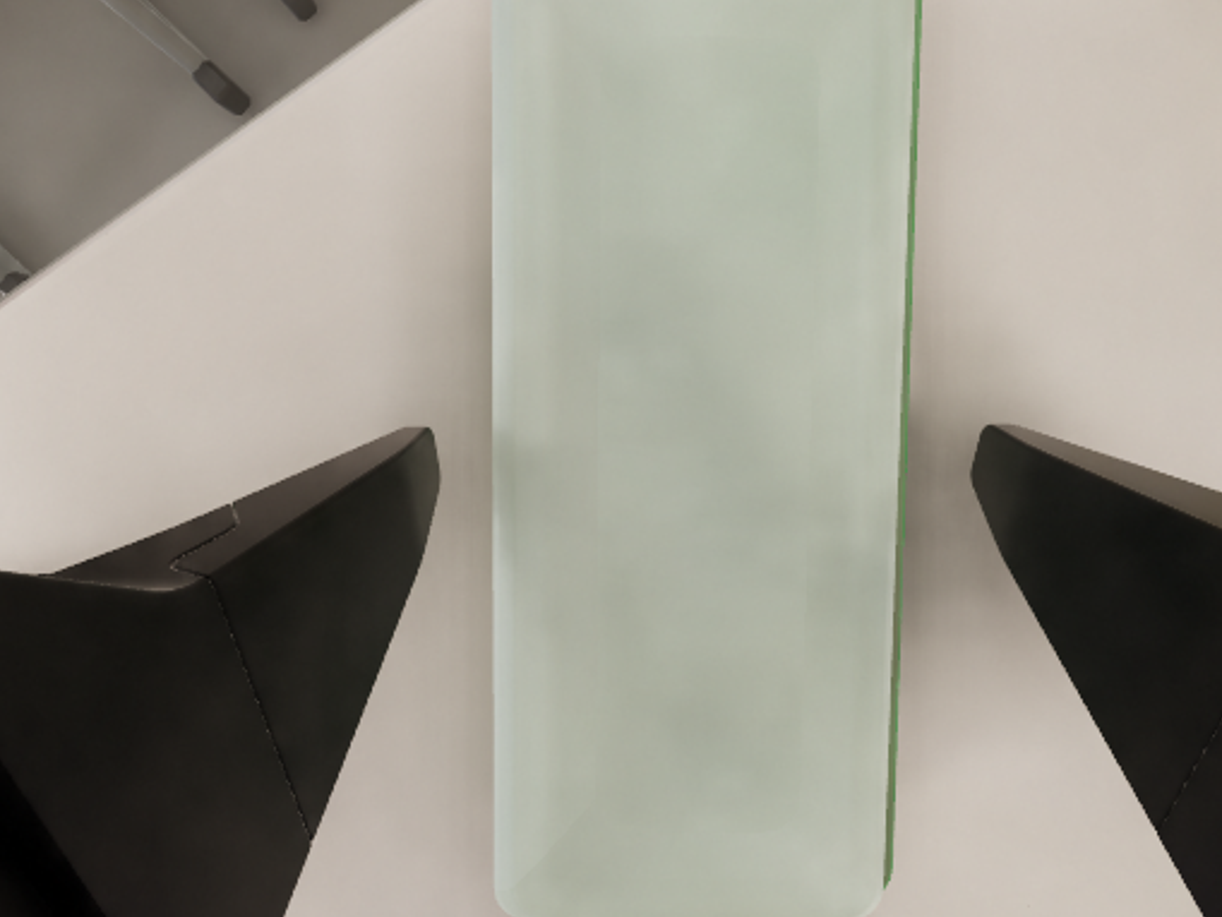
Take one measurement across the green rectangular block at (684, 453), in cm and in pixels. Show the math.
Real size ≈ 6.4 cm
Opposite edges: (492, 453), (907, 453)
Size in the image = 907 − 492 = 415 px
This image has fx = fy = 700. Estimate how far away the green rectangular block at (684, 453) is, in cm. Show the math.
Distance = focal length × real size / size in the image = 700 × 6.4 / 415 = 10.8 cm
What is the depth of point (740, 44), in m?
0.099
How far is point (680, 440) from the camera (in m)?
0.103
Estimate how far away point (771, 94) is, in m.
0.100
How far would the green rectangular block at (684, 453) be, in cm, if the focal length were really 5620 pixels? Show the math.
Distance = focal length × real size / size in the image = 5620 × 6.4 / 415 = 86.7 cm
